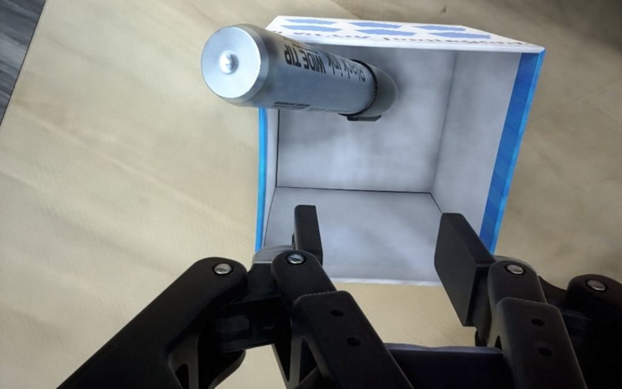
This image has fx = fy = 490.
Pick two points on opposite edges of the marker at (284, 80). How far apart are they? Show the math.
Real size ≈ 2.1 cm
Edges: (274, 108), (299, 41)
Size in the image = sqrt((299 - 274)^2 + (108 - 41)^2) = 72 px
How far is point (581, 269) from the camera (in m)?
0.295
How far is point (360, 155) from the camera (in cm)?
26.2
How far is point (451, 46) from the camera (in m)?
0.153
